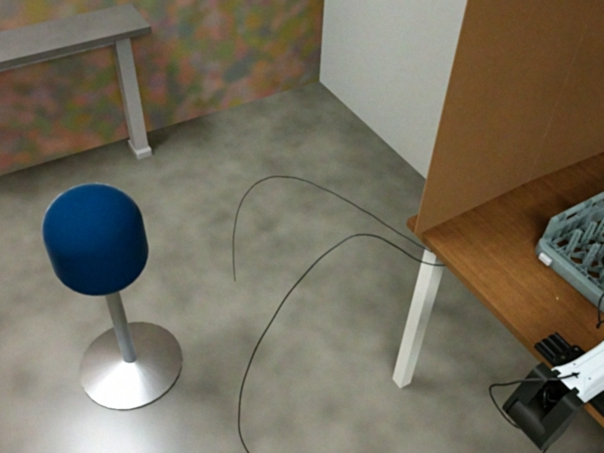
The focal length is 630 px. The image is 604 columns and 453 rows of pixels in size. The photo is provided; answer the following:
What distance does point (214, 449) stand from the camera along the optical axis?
195.3cm

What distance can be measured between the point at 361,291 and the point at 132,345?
866mm

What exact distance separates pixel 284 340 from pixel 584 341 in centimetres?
110.6

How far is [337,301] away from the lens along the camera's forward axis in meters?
2.38

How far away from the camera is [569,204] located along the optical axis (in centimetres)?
170.6

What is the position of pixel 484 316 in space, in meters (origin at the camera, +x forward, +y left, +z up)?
(2.353, -0.677, -0.334)

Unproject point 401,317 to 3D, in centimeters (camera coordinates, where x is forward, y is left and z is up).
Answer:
(233.8, -36.6, -33.4)

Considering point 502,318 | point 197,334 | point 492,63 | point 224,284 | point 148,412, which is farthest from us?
point 224,284

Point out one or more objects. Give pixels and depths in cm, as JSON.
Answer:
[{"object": "grey dishwasher rack", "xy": [583, 216], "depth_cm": 161.6}]

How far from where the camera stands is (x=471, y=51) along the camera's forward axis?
4.142 ft

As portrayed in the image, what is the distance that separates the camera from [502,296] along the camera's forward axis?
147.2 cm

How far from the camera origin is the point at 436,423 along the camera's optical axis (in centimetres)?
204.0

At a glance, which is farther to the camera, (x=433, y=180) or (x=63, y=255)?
(x=63, y=255)

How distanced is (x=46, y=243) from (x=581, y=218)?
136.6cm

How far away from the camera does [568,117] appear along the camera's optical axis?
1654 mm

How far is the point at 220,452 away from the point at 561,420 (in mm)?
1195

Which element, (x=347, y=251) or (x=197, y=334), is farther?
(x=347, y=251)

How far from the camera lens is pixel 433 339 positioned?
2.27 meters
